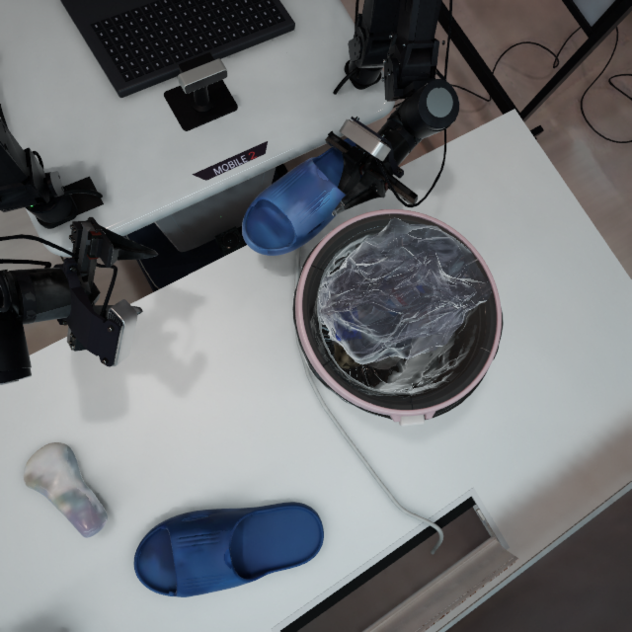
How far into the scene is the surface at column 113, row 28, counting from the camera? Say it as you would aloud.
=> eighty-seven centimetres
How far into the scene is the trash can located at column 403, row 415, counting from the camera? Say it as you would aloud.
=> fifty-five centimetres
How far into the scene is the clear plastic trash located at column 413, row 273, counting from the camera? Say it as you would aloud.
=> fifty-four centimetres
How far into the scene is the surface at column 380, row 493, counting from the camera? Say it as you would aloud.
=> seventy-nine centimetres
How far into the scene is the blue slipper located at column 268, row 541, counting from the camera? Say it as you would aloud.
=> seventy-three centimetres
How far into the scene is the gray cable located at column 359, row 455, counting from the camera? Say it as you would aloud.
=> seventy-nine centimetres
